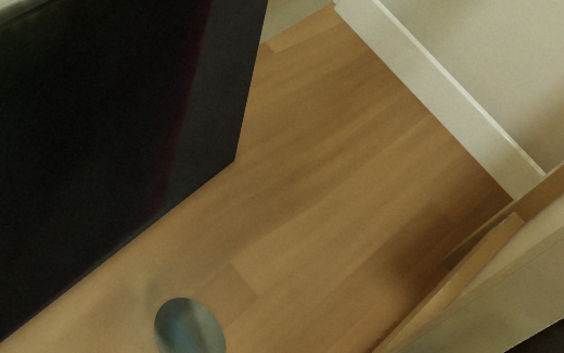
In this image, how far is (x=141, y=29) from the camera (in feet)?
3.099

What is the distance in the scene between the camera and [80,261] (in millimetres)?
1164

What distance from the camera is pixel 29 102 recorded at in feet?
2.838

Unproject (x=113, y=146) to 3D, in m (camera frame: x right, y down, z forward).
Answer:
(-0.198, -0.037, 1.049)

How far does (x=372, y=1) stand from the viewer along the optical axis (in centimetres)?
155.0

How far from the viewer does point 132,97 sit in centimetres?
101.7

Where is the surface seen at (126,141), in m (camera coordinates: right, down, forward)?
(-0.187, -0.042, 1.068)

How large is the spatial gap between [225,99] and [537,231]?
0.443m

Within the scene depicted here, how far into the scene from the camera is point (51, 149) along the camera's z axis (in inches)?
37.29

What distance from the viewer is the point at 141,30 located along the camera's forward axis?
0.946 meters

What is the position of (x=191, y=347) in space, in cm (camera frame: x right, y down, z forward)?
(-12.1, 22.4, 121.8)

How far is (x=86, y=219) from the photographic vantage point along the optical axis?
1107 mm

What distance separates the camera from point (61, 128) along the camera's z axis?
3.077 ft
